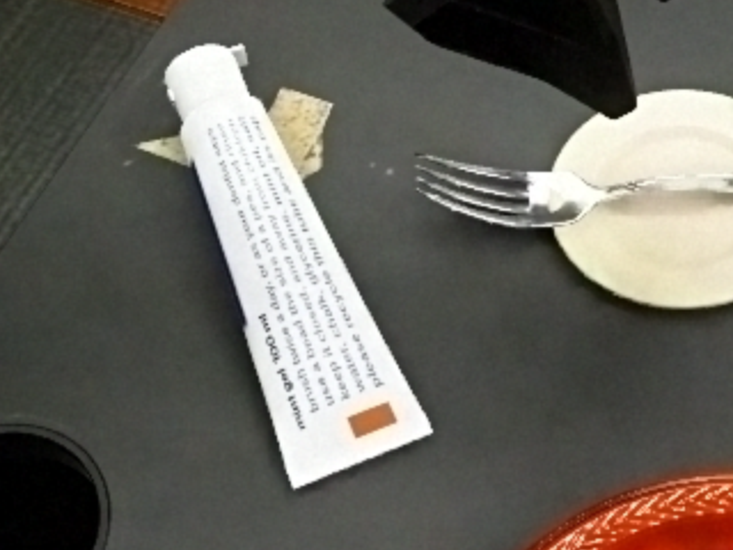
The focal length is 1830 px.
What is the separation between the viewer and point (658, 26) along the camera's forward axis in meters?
0.711

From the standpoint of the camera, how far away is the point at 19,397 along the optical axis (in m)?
0.655

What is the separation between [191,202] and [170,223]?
0.011m

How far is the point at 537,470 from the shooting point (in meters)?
0.613

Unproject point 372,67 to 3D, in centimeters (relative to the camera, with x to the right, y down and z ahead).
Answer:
(0.2, -8.2, 71.8)

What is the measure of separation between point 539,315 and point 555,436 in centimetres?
4.8

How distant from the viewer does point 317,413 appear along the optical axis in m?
0.626

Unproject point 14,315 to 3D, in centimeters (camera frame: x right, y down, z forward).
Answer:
(-12.8, 1.4, 67.4)

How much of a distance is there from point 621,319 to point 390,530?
0.111 meters

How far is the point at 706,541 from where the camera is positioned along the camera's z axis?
54.6cm

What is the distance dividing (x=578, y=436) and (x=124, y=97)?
0.769 feet

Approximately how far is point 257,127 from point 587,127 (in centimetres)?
12.3

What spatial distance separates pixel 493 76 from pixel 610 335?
0.125 metres

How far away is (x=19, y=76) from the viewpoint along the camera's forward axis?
173.1cm

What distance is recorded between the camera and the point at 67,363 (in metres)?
0.660

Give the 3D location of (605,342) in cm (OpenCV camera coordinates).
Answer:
(8.3, 2.3, 63.6)

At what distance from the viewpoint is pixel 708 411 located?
61.6 centimetres

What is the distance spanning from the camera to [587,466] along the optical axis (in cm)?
61.1
